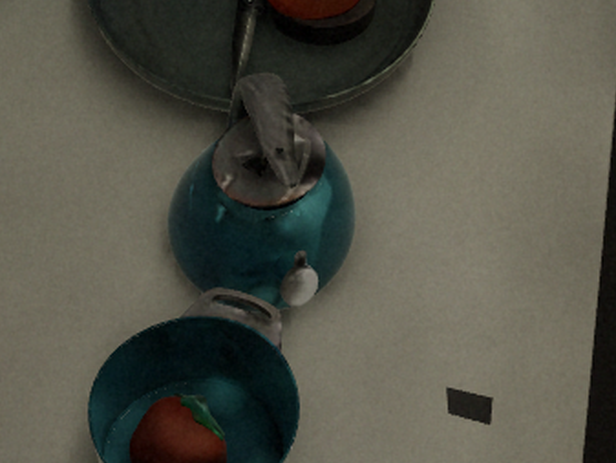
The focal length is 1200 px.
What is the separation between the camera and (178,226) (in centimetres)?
75.8

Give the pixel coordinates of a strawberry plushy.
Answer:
[178,438]

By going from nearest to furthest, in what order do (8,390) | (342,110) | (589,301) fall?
(8,390)
(589,301)
(342,110)

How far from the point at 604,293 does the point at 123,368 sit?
3.691 ft

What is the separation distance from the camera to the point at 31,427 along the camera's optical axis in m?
0.714

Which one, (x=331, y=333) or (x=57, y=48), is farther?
(x=57, y=48)

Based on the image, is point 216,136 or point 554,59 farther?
point 554,59

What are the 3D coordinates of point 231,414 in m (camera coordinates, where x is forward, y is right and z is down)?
(0.725, -0.047, 0.111)

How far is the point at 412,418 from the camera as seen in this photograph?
2.407ft

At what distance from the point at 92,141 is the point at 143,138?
35 mm

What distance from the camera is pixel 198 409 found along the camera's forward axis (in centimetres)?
67.1

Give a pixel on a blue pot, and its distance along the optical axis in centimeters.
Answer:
[178, 354], 70.3 centimeters

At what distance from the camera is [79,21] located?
0.877 meters

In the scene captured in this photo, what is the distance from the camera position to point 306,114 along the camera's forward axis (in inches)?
33.38

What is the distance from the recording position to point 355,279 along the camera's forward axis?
30.78 inches

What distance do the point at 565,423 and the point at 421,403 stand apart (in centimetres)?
9.1

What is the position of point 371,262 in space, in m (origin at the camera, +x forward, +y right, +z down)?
(0.789, 0.042, 0.020)

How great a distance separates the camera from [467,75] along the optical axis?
34.48 inches

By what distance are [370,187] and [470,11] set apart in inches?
7.06
